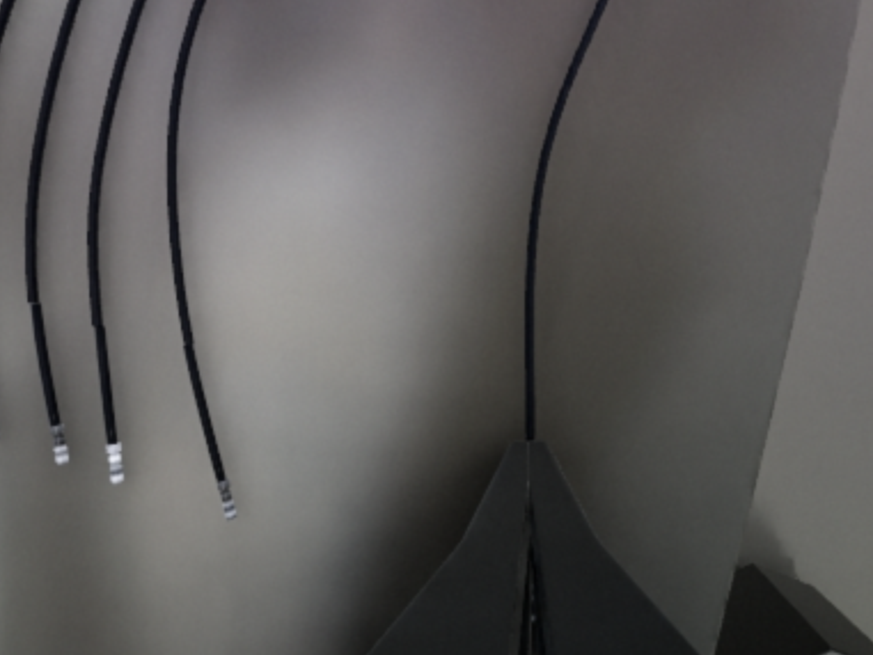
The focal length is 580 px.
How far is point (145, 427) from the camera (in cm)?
11.5
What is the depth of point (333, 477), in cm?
11.3
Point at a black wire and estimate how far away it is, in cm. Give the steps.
Position in the image: (106, 388)
Endpoints: (99, 327), (118, 482)
Size in pixels = √((118 - 99)² + (482 - 327)²) = 156 px
True size ≈ 3.0 cm
Distance = focal length · true size / size in pixels = 580 · 3.0 / 156 = 11.2 cm
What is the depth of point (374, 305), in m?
0.114
